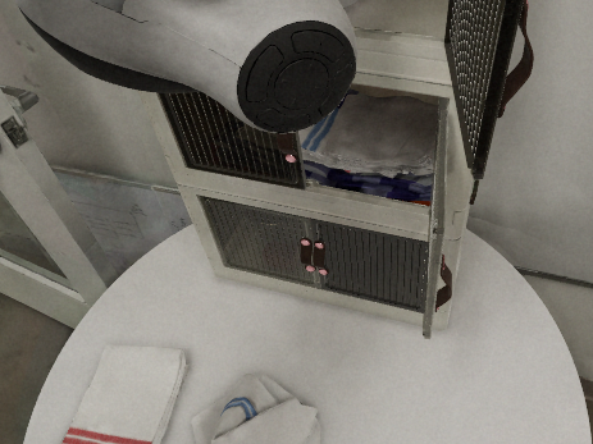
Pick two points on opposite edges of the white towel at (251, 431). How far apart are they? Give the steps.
Real span ~ 20.2 cm
Opposite edges: (193, 431), (320, 431)
Span in the image = 320 - 193 = 127 px
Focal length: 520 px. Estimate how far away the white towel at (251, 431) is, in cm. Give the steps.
Depth = focal length * real span / span in the image = 520 * 20.2 / 127 = 82.7 cm
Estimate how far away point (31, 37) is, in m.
1.160
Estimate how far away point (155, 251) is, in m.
1.080
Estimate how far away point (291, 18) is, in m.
0.254
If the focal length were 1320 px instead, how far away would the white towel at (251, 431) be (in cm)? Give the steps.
Depth = focal length * real span / span in the image = 1320 * 20.2 / 127 = 210.0 cm
